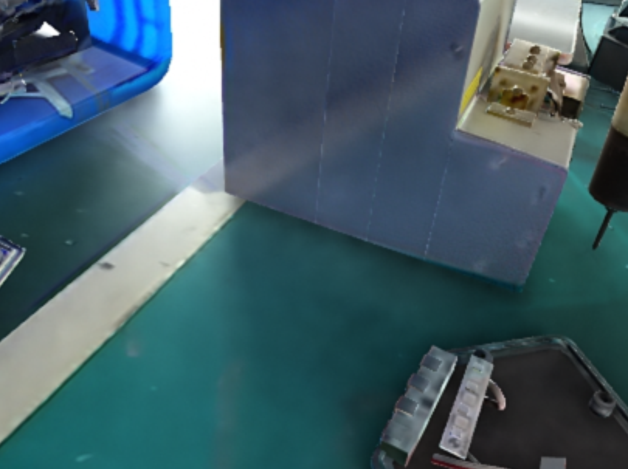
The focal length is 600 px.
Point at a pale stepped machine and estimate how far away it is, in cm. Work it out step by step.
Pixel: (424, 143)
Opposite edges: (220, 41), (578, 127)
Size in the image = √((578 − 220)² + (127 − 41)²) = 368 px
True size ≈ 18.9 cm
Distance = focal length × true size / size in the image = 600 × 18.9 / 368 = 30.8 cm
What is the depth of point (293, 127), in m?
0.317
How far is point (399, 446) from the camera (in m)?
0.228
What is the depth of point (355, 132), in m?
0.304
